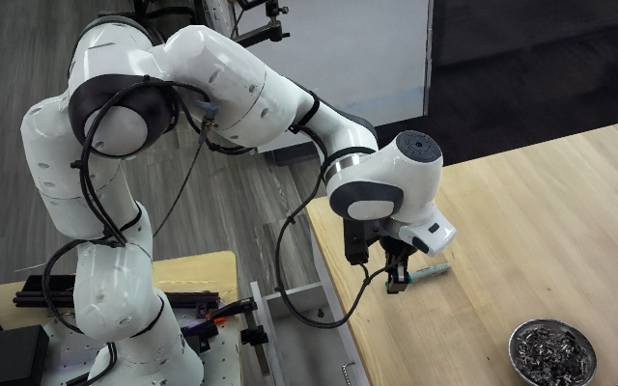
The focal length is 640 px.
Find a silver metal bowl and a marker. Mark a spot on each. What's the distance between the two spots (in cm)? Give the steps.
Silver metal bowl: pixel (586, 345), depth ≈ 110.1 cm
Marker: pixel (423, 275), depth ≈ 126.3 cm
Gap in the image plane ≈ 27.1 cm
Depth gap = 126.3 - 110.1 = 16.2 cm
Total distance = √(gap in the image plane² + depth gap²) = √(27.1² + 16.2²) = 31.6 cm
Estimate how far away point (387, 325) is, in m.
1.206
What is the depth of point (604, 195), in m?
1.402
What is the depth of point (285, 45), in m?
2.474
